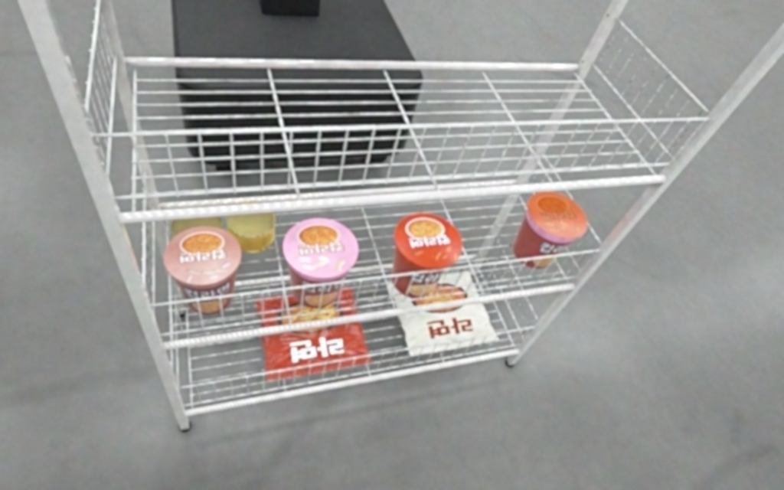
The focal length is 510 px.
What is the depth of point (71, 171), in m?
1.262
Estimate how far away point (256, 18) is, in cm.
128.0
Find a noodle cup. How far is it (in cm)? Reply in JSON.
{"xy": [201, 254], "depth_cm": 67.5}
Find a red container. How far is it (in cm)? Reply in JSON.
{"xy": [432, 243], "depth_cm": 75.6}
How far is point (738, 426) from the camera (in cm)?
115.9
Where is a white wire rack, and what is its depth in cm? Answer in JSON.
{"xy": [47, 25], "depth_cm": 33.2}
